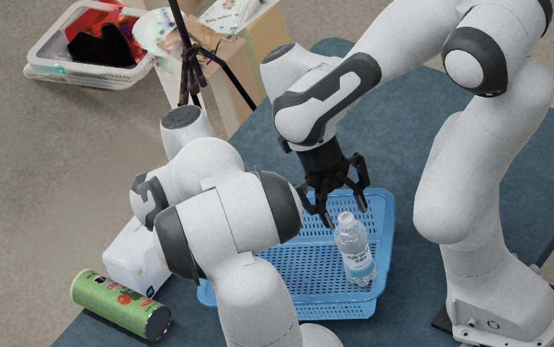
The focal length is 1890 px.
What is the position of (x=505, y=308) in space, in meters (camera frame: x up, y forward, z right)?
(-0.232, 3.255, 0.393)

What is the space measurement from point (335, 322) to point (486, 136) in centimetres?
60.9

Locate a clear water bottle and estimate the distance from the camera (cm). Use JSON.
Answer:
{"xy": [356, 251], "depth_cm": 339.4}

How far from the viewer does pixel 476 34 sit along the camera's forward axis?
9.263 feet

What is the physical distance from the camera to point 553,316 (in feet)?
10.841

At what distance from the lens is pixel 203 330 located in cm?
348.6

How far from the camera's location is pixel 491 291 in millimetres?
3256

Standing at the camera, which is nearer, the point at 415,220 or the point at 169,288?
the point at 415,220

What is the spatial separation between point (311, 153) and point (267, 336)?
619 millimetres

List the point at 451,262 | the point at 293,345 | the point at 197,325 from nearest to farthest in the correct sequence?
the point at 293,345, the point at 451,262, the point at 197,325

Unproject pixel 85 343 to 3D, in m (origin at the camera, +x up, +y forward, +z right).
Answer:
(-0.317, 3.528, -0.357)

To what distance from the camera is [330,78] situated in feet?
9.964

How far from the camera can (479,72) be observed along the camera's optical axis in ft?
9.266

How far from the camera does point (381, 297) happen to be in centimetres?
344.7

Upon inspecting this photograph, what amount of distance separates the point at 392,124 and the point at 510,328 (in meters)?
0.620

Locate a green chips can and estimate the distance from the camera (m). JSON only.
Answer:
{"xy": [129, 307], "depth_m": 3.473}

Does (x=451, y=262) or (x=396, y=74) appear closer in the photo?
(x=396, y=74)

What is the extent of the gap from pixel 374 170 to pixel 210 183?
966 millimetres

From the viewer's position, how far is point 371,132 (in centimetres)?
374.2
